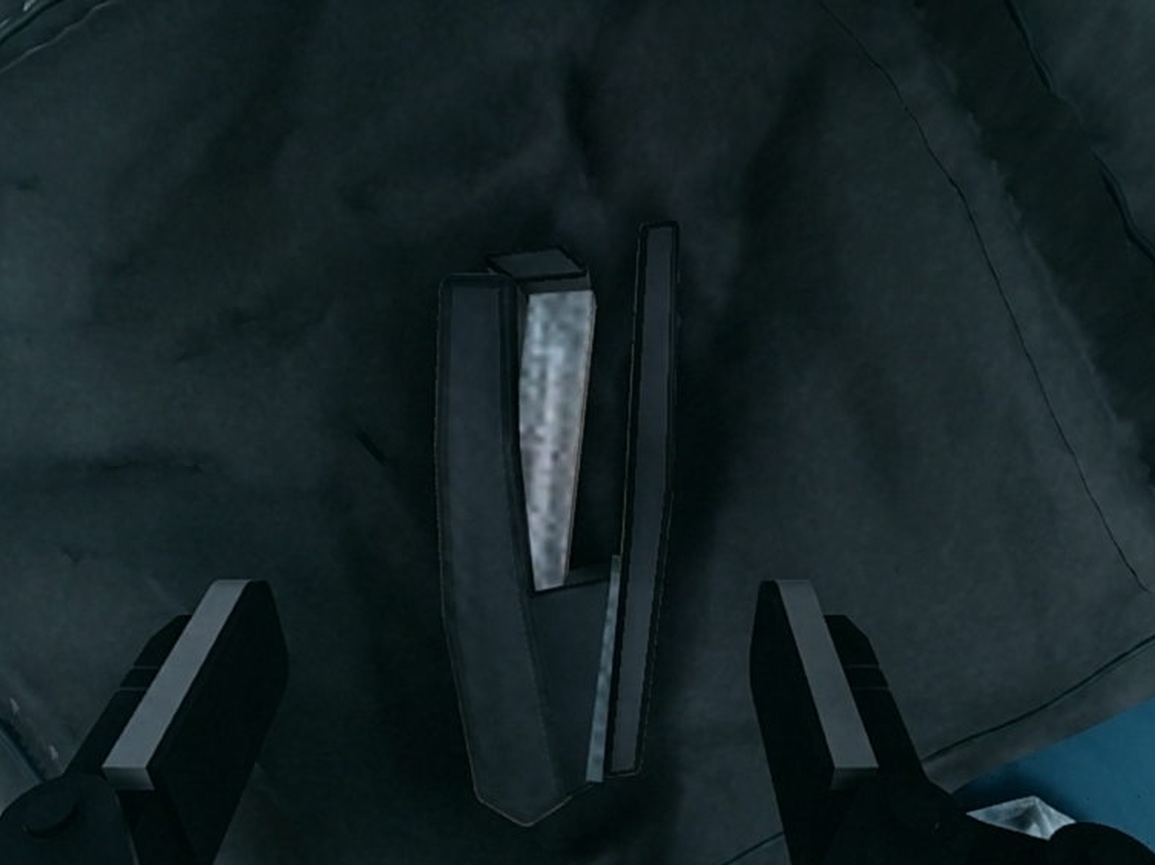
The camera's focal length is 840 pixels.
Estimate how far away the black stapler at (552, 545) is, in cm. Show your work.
Physical size ~ 12.4 cm
Edge pixels: (544, 817), (561, 245)
Apparent size = sqrt((561 - 544)**2 + (817 - 245)**2) = 572 px
Distance = focal length * physical size / apparent size = 840 * 12.4 / 572 = 18.2 cm
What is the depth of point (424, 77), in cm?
18.6
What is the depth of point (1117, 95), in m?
0.164
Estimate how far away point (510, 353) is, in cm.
17.9
